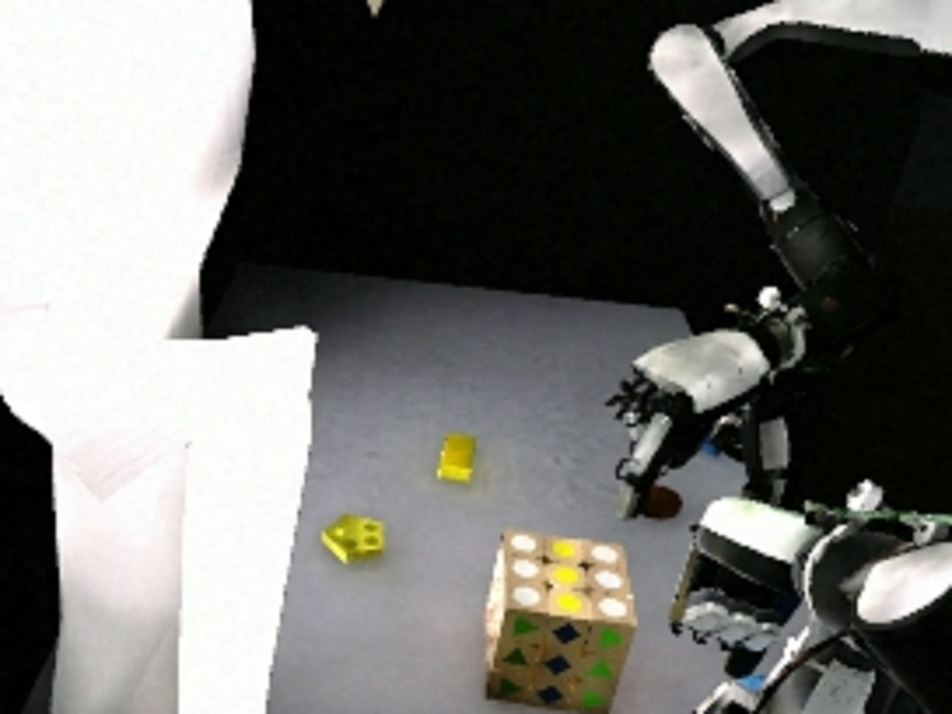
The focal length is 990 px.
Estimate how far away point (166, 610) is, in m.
0.632
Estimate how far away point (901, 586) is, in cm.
41.0
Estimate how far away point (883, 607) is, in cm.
40.7
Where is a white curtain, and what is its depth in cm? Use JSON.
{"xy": [176, 218], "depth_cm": 86.5}
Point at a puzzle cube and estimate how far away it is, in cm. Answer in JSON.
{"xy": [572, 635], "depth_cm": 67.0}
